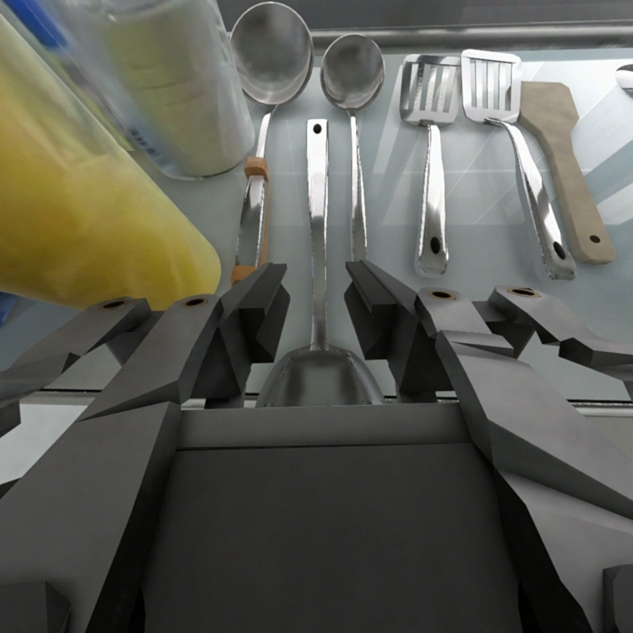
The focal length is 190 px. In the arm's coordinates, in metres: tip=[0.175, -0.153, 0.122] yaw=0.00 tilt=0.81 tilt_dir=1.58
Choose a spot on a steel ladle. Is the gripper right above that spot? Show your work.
Steel ladle: at (261, 38)
Going straight down, the gripper lands at: (317, 307)
Gap right in the image ≈ -0.062 m
Gap up in the image ≈ 0.362 m
Image right, in the arm's axes = (cos(yaw), sin(yaw)) = (cos(0.00), sin(0.00)) = (1.000, 0.000)
Image up, in the arm's axes = (-sin(yaw), cos(yaw)) = (0.000, 1.000)
Move = gap right × image right + gap up × image up = -0.062 × (1.000, 0.000) + 0.362 × (0.000, 1.000) = (-0.062, 0.362) m
Target = tip + move = (0.175, -0.153) + (-0.062, 0.362) = (0.113, 0.209) m
Distance to move = √((-0.062)² + 0.362²) = 0.367 m
Lined up (within 0.02 m)? 0.367 ≥ 0.02, so no
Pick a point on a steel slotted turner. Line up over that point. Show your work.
Steel slotted turner: at (559, 264)
Going straight down, the gripper lands at: (317, 307)
Gap right in the image ≈ 0.195 m
Gap up in the image ≈ 0.028 m
Image right, in the arm's axes = (cos(yaw), sin(yaw)) = (cos(0.00), sin(0.00)) = (1.000, 0.000)
Image up, in the arm's axes = (-sin(yaw), cos(yaw)) = (0.000, 1.000)
Move = gap right × image right + gap up × image up = 0.195 × (1.000, 0.000) + 0.028 × (0.000, 1.000) = (0.195, 0.028) m
Target = tip + move = (0.175, -0.153) + (0.195, 0.028) = (0.370, -0.125) m
Distance to move = √(0.195² + 0.028²) = 0.197 m
Lined up already (within 0.02 m)? 0.197 ≥ 0.02, so no
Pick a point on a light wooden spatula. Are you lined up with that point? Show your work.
Light wooden spatula: at (584, 232)
Going straight down, the gripper lands at: (317, 307)
Gap right in the image ≈ 0.253 m
Gap up in the image ≈ 0.070 m
Image right, in the arm's axes = (cos(yaw), sin(yaw)) = (cos(0.00), sin(0.00)) = (1.000, 0.000)
Image up, in the arm's axes = (-sin(yaw), cos(yaw)) = (0.000, 1.000)
Move = gap right × image right + gap up × image up = 0.253 × (1.000, 0.000) + 0.070 × (0.000, 1.000) = (0.253, 0.070) m
Target = tip + move = (0.175, -0.153) + (0.253, 0.070) = (0.428, -0.083) m
Distance to move = √(0.253² + 0.070²) = 0.263 m
Lined up (within 0.02 m)? 0.263 ≥ 0.02, so no
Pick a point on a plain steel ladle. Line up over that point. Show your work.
Plain steel ladle: at (358, 70)
Going straight down, the gripper lands at: (317, 307)
Gap right in the image ≈ 0.061 m
Gap up in the image ≈ 0.322 m
Image right, in the arm's axes = (cos(yaw), sin(yaw)) = (cos(0.00), sin(0.00)) = (1.000, 0.000)
Image up, in the arm's axes = (-sin(yaw), cos(yaw)) = (0.000, 1.000)
Move = gap right × image right + gap up × image up = 0.061 × (1.000, 0.000) + 0.322 × (0.000, 1.000) = (0.061, 0.322) m
Target = tip + move = (0.175, -0.153) + (0.061, 0.322) = (0.236, 0.169) m
Distance to move = √(0.061² + 0.322²) = 0.328 m
Lined up already (within 0.02 m)? 0.328 ≥ 0.02, so no
